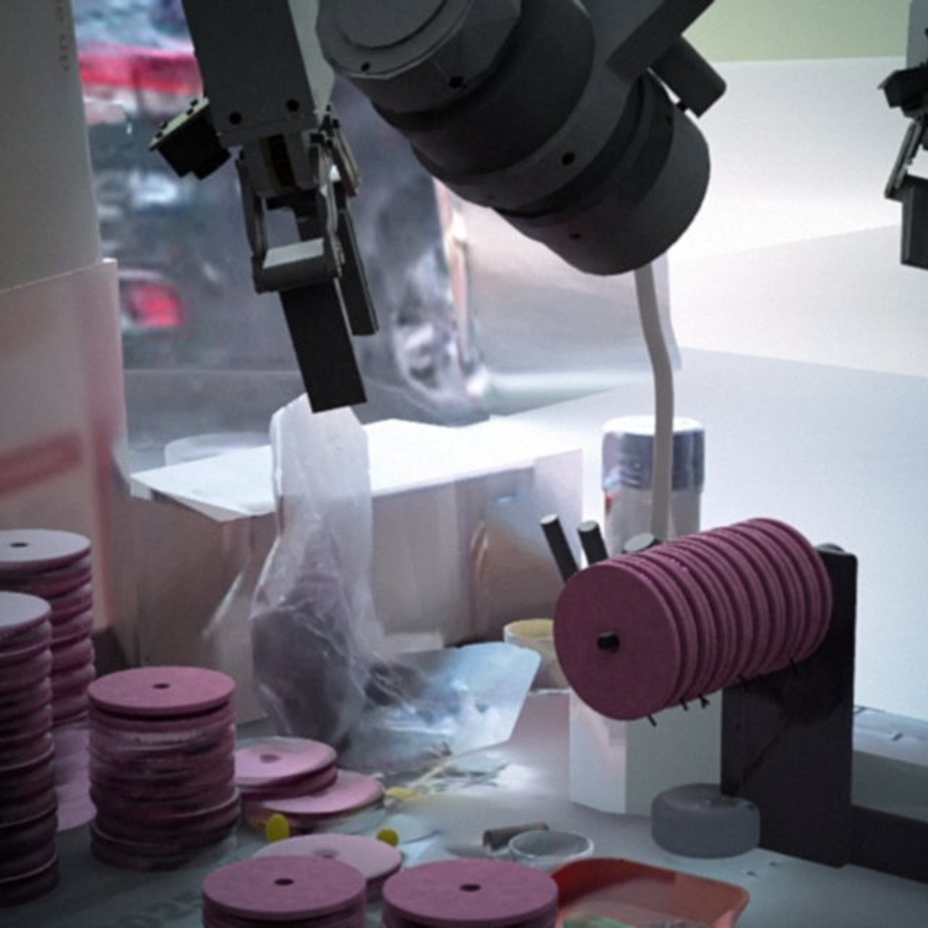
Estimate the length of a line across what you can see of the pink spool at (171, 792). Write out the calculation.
Real span ≈ 8.6 cm
Edges: (89, 795), (234, 790)
Apparent span = √((234 − 89)² + (795 − 790)²) = 145 px
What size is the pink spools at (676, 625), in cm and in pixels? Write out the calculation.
Real span ≈ 16.8 cm
Edges: (561, 667), (826, 572)
Apparent span = √((826 − 561)² + (667 − 572)²) = 282 px
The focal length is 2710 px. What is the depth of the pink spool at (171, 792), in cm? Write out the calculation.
Distance = focal length × real span / apparent span = 2710 × 8.6 / 145 = 160.7 cm
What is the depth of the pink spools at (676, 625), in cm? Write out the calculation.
Distance = focal length × real span / apparent span = 2710 × 16.8 / 282 = 161.4 cm
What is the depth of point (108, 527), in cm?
197.2
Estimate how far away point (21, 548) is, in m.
1.67
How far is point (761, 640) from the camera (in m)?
1.51
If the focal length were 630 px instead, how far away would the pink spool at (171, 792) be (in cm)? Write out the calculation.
Distance = focal length × real span / apparent span = 630 × 8.6 / 145 = 37.4 cm
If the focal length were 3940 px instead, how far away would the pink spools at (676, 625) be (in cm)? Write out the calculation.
Distance = focal length × real span / apparent span = 3940 × 16.8 / 282 = 234.7 cm
